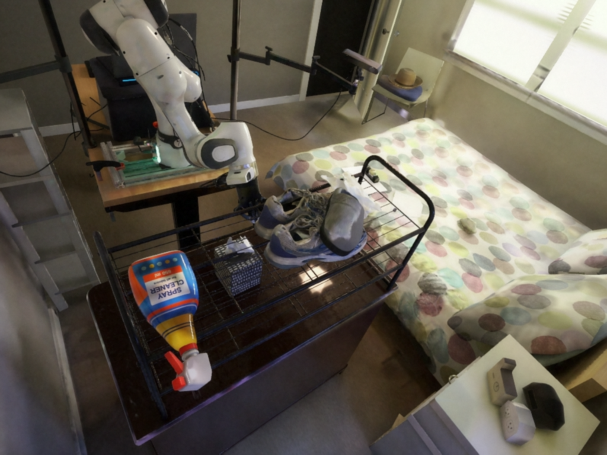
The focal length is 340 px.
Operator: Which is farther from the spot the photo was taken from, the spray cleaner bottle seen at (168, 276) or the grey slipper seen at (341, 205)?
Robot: The grey slipper.
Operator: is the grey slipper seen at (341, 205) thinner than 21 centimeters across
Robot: Yes.
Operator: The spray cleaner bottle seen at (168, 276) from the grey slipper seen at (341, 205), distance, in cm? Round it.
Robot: ~41 centimeters.
